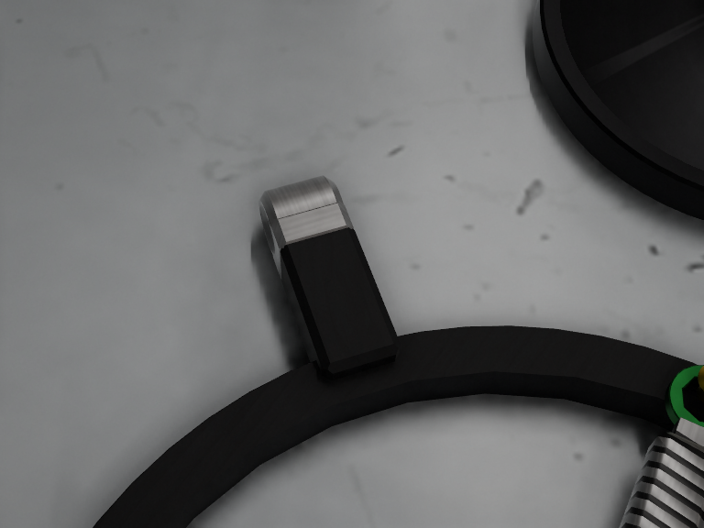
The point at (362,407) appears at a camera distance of twenty-six centimetres.
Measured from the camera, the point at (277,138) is thirty-one centimetres away.
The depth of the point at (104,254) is twenty-nine centimetres.
